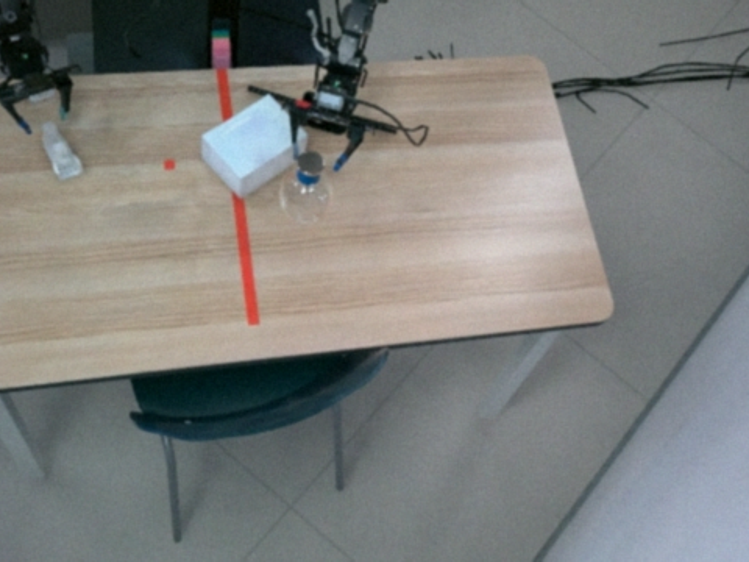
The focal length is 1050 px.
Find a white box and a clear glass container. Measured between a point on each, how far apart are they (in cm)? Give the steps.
White box: at (266, 144), depth ~ 189.1 cm
Clear glass container: at (309, 202), depth ~ 185.3 cm
Offset across the image ~ 13.5 cm
Depth offset = 189.1 - 185.3 = 3.8 cm
Straight-line distance = sqrt(offset across the image**2 + depth offset**2) = sqrt(13.5**2 + 3.8**2) = 14.0 cm
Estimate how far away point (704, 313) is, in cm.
283.7
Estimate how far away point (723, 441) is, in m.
1.522
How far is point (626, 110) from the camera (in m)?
3.083
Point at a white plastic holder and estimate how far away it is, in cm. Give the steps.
Pixel: (50, 139)
Edge pixels: (45, 123), (72, 176)
Apparent size = sqrt((72 - 45)**2 + (176 - 123)**2) = 59 px
Actual size ~ 10.1 cm
Distance from the camera = focal length * actual size / apparent size = 1050 * 10.1 / 59 = 179.7 cm
